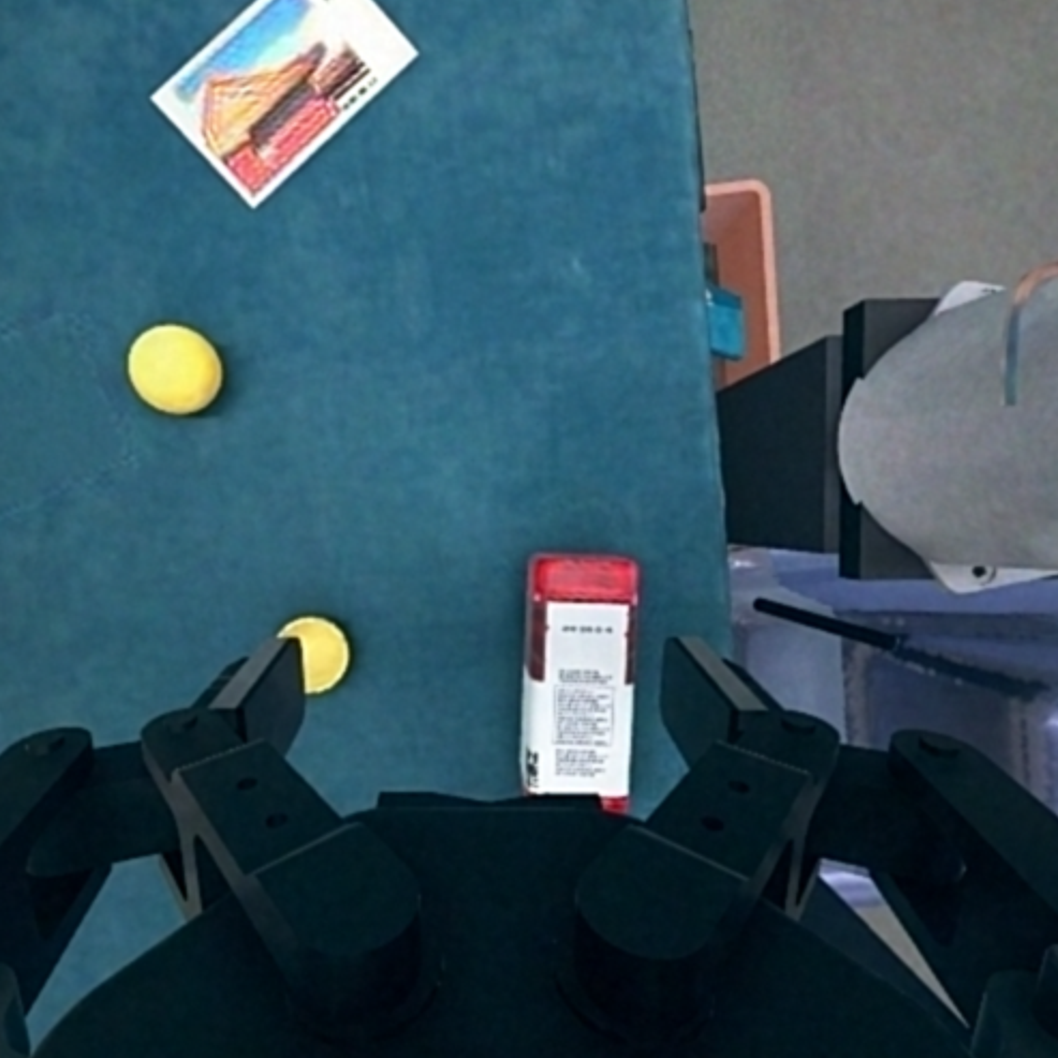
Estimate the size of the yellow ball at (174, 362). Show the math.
True span ~ 4.8 cm
Opposite edges: (174, 326), (174, 411)
Apparent span = 411 - 326 = 85 px
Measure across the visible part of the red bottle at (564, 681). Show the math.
True span ~ 6.1 cm
Opposite edges: (523, 680), (632, 684)
Apparent span = sqrt((632 - 523)**2 + (684 - 680)**2) = 109 px
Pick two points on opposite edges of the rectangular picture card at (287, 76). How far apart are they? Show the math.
True span ~ 9.3 cm
Opposite edges: (235, 19), (336, 130)
Apparent span = sqrt((336 - 235)**2 + (130 - 19)**2) = 150 px
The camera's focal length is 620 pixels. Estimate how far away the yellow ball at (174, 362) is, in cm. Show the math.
Depth = focal length * true span / apparent span = 620 * 4.8 / 85 = 35.0 cm
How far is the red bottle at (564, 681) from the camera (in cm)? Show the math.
Depth = focal length * true span / apparent span = 620 * 6.1 / 109 = 34.7 cm
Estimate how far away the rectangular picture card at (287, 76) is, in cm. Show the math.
Depth = focal length * true span / apparent span = 620 * 9.3 / 150 = 38.4 cm
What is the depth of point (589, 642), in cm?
34.3
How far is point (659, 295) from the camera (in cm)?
39.2
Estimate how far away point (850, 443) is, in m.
0.372
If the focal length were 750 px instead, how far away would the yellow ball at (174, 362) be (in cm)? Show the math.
Depth = focal length * true span / apparent span = 750 * 4.8 / 85 = 42.4 cm
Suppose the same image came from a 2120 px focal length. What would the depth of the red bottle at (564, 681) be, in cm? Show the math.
Depth = focal length * true span / apparent span = 2120 * 6.1 / 109 = 118.6 cm
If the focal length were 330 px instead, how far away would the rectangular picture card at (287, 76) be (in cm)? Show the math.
Depth = focal length * true span / apparent span = 330 * 9.3 / 150 = 20.5 cm
